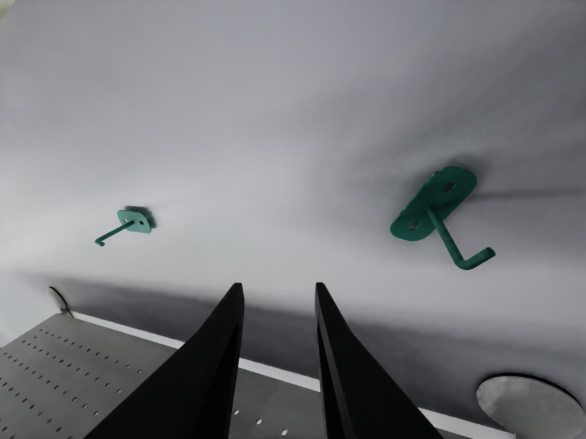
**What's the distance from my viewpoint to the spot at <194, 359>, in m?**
0.078 m.

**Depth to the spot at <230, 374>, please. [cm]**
Its depth is about 10.6 cm.

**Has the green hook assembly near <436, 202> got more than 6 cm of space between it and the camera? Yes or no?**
yes

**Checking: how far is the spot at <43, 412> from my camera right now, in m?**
0.326 m, roughly.

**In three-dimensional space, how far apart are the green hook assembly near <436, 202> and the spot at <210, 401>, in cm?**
Approximately 12.7 cm.

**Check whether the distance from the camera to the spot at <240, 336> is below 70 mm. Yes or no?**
no

